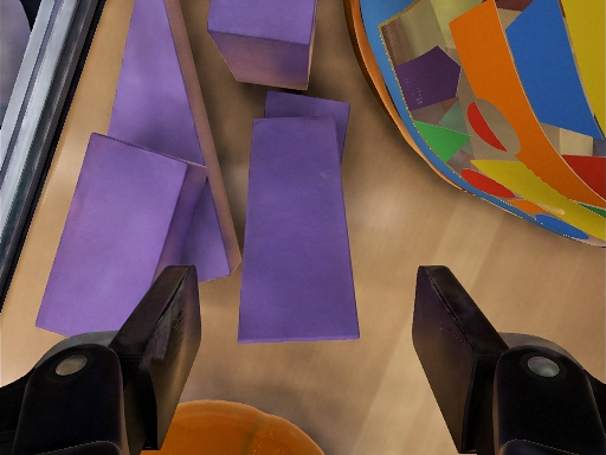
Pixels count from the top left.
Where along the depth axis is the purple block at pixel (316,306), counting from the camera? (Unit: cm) 13.9 cm
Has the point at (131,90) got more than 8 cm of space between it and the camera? yes
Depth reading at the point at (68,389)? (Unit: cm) 6.0 cm
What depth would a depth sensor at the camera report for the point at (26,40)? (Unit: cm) 31.9 cm
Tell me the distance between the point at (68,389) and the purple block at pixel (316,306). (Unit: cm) 8.7 cm
